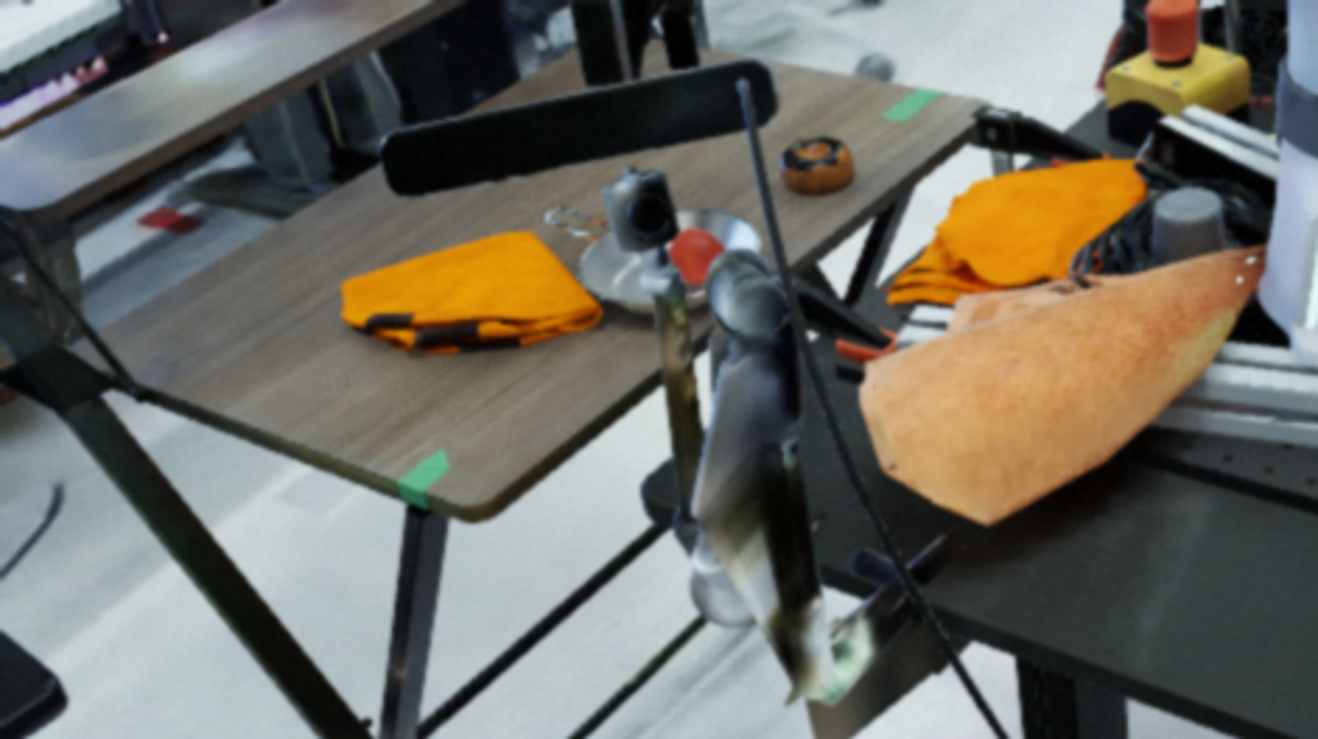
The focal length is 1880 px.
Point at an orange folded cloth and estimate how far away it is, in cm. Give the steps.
Pixel: (432, 317)
Edge pixels: (359, 333), (570, 274)
Size in pixels = √((570 − 359)² + (333 − 274)²) = 219 px
Physical size ≈ 16.0 cm
Distance = focal length × physical size ÷ size in pixels = 1880 × 16.0 ÷ 219 = 137.4 cm
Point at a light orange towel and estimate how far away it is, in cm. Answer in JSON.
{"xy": [994, 390], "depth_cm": 102.6}
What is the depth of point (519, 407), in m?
1.288
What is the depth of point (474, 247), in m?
1.447
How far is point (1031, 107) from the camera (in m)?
3.188
